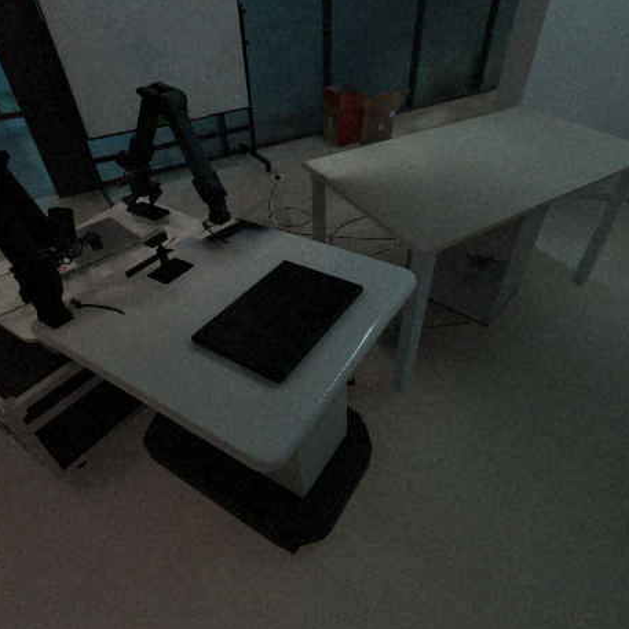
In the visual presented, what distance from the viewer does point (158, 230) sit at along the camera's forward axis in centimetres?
121.7

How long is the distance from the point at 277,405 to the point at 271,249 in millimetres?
598

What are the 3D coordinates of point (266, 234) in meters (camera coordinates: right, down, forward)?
(-0.159, -0.263, 1.401)

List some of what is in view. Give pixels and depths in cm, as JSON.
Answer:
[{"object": "black laptop", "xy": [308, 295], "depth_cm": 111.1}]

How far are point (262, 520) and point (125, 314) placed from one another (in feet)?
2.439

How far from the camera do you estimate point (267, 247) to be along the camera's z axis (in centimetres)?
134.2

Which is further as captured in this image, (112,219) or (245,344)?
(112,219)

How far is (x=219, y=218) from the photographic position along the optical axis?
144.0 cm

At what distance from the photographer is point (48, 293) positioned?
1.059 meters

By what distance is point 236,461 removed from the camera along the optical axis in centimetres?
147.3

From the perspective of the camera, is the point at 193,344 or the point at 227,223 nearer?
the point at 193,344

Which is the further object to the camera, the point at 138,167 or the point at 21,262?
the point at 138,167

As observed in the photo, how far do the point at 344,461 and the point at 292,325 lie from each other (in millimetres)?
671

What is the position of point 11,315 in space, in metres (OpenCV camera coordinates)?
(-0.866, 0.003, 1.239)

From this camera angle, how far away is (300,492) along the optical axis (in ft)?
4.350

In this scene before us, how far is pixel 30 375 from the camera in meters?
1.316

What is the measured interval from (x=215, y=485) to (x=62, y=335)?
26.84 inches

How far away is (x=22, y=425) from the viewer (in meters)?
1.270
